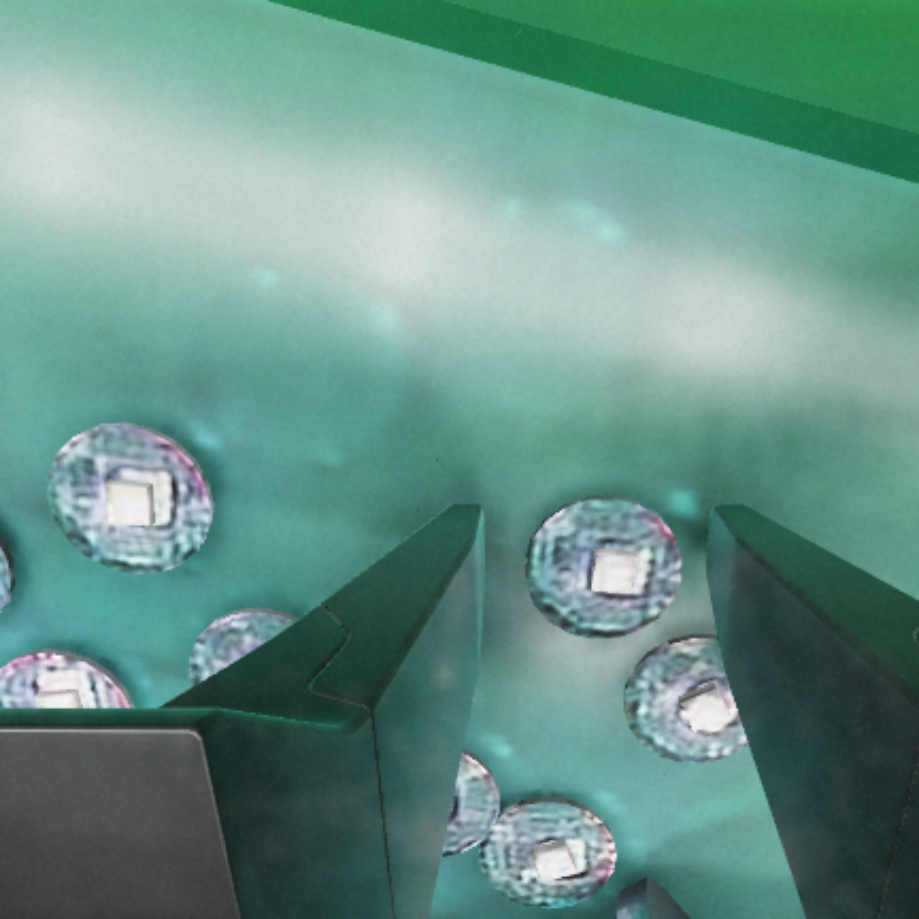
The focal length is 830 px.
how far to strafe and how far to raise or lower to aim at the point at [288, 209]
Round it.
Answer: Left 4 cm / up 4 cm.
What vertical offset, in the gripper frame, lies between the point at [471, 171] and the gripper's approach axis? Round it.
Answer: Up 5 cm.
Must the jaws be moved left so they line up with the point at [471, 171]?
Answer: Yes.
